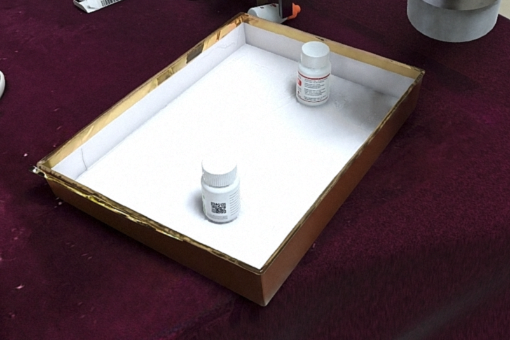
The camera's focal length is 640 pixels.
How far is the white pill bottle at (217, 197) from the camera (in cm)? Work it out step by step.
True span ≈ 3.3 cm
Opposite edges: (202, 199), (241, 196)
Span in pixels = sqrt((241 - 202)^2 + (199 - 196)^2) = 39 px
Distance from the camera = focal length * true span / span in pixels = 640 * 3.3 / 39 = 54.2 cm
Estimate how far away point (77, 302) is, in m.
0.49
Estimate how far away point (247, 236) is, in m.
0.55
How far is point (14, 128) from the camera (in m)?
0.64
